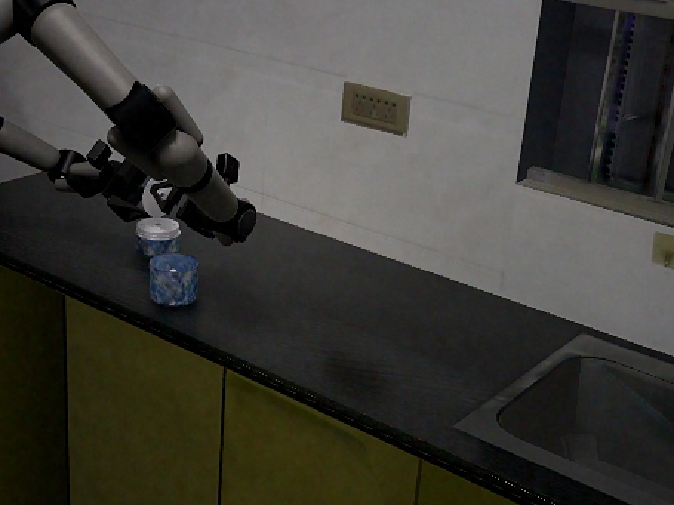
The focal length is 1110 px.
The camera's distance to the blue patterned cup @ (x=178, y=283) comes out to 1.9 m.
The camera's distance to the beige wall socket @ (x=390, y=111) comes out to 2.2 m.
The camera's distance to the spot at (x=86, y=499) comes out to 2.2 m.
The camera's distance to the spot at (x=88, y=496) comes out to 2.2 m.
The camera's distance to the spot at (x=566, y=19) comes out to 2.0 m.
